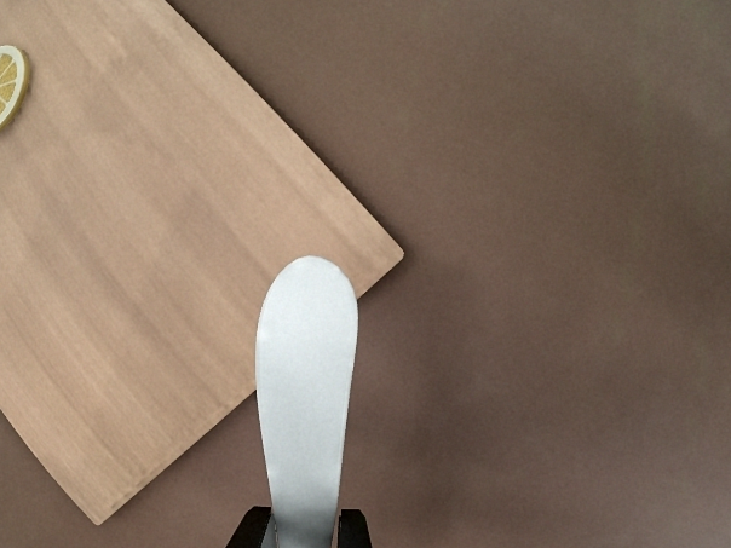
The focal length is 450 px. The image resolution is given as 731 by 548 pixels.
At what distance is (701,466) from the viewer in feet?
0.743

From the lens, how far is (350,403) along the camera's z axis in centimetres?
21.8

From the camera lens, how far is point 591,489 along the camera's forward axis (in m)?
0.224

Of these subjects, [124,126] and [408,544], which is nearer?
[124,126]

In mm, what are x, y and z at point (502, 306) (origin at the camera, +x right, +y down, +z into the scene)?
(69, 16, 218)

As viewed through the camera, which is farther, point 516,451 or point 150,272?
point 516,451

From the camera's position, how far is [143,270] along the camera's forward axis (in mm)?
198

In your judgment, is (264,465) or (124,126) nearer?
(124,126)

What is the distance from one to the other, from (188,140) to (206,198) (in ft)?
0.101

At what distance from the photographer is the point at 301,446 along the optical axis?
0.373 ft

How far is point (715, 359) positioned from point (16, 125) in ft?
1.474

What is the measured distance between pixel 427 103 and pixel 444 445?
176 mm

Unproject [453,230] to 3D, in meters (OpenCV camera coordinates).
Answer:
(0.043, -0.021, 0.216)

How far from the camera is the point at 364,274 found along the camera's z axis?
0.659ft

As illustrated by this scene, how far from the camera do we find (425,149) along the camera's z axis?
21.5 cm

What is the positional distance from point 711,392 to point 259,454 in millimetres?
281

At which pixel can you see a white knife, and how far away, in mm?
(291, 426), 113 mm

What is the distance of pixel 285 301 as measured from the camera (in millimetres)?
112
